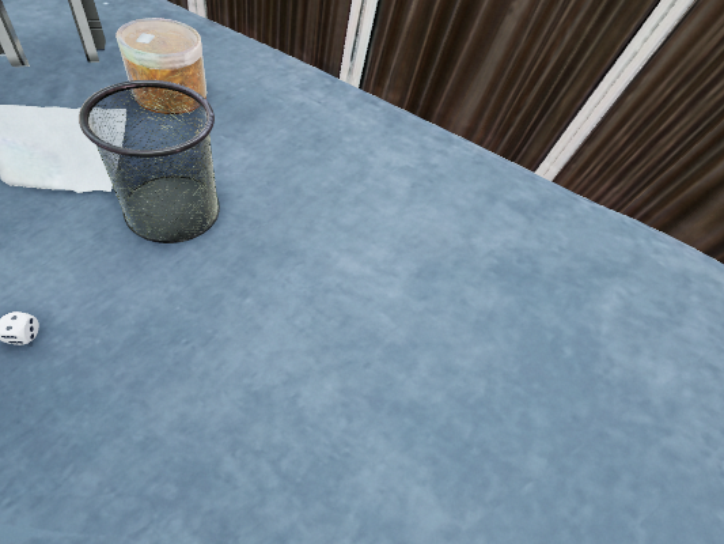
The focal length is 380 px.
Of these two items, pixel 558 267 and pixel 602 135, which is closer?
pixel 558 267

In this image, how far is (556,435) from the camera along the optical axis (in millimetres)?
295

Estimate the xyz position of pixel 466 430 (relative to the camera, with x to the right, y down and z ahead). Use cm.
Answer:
(7.5, 11.5, 28.1)

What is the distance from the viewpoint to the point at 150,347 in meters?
0.261

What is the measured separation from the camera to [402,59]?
698 millimetres

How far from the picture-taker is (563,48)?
0.685 meters

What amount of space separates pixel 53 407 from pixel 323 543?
0.616 ft

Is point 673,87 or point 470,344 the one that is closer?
point 470,344

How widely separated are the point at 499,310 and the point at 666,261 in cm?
23.7

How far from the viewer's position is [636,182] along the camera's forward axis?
2.445 ft

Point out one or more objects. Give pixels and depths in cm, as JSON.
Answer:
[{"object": "black mesh cup", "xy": [155, 138], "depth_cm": 31.5}, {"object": "white die", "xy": [12, 324], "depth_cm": 23.2}]

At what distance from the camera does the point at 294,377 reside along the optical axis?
27.3cm

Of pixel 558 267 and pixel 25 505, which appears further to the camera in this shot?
pixel 558 267

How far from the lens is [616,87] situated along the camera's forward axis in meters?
0.716

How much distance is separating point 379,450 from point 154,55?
0.409 m

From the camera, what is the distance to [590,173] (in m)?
0.808

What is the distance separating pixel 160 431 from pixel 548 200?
1.500 ft

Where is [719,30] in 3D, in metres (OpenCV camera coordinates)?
(0.521, -0.354, 0.595)
